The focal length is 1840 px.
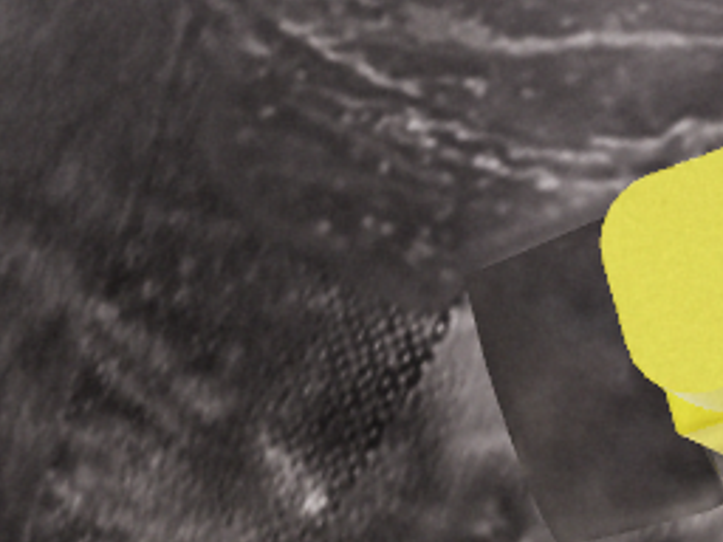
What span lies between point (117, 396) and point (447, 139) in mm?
74

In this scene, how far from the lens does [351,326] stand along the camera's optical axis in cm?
30.9

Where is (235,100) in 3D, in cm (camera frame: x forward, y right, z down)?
(32.7, -2.2, -3.0)

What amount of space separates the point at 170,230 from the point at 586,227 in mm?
77

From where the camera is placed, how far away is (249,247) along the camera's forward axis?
320 millimetres

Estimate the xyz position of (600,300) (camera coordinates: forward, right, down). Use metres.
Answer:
(0.292, 0.038, 0.005)

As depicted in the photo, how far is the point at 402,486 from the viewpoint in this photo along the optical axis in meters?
0.299

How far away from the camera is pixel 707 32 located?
0.963 feet

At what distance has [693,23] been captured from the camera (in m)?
0.295

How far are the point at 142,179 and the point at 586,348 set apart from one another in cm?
9.0

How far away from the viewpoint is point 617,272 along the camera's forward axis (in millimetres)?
233

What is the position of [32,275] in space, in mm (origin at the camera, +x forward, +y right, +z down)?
(337, -59, 1)

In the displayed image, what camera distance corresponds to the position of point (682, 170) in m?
0.232

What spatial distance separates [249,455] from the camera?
0.312 meters

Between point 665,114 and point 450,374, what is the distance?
0.055 metres

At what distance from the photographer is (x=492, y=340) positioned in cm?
29.8
